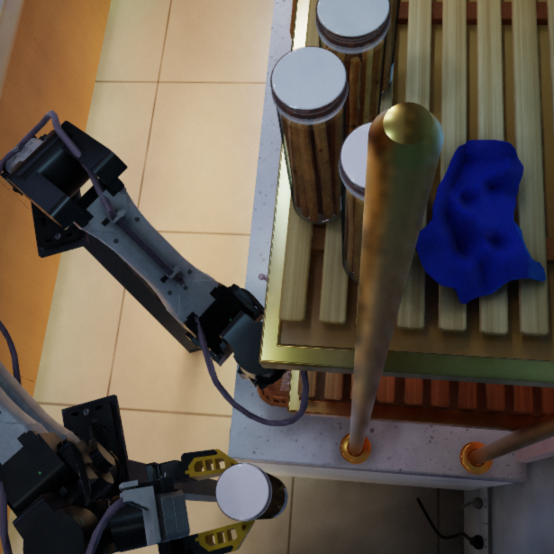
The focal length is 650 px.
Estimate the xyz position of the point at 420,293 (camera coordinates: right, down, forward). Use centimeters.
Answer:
(13.5, 1.5, 61.8)

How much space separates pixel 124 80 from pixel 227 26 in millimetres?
439

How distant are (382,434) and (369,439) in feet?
0.084

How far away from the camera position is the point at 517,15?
0.711 metres

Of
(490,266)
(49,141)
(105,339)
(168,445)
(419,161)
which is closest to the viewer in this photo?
(419,161)

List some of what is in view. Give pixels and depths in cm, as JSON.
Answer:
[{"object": "blue cloth", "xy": [475, 227], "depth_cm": 60.1}]

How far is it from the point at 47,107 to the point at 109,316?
67.5 centimetres

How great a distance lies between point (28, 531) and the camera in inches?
23.78

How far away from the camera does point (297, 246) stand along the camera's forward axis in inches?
25.43

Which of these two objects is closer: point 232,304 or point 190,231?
point 232,304

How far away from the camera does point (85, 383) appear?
2066 millimetres

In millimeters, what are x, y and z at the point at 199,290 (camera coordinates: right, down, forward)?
(-88, 15, 747)

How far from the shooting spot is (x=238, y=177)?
7.418ft

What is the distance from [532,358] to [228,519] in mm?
1474

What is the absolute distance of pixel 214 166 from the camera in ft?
7.495

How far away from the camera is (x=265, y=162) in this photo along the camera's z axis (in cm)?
147.7

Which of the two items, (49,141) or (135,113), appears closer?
(49,141)

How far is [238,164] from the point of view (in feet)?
7.473
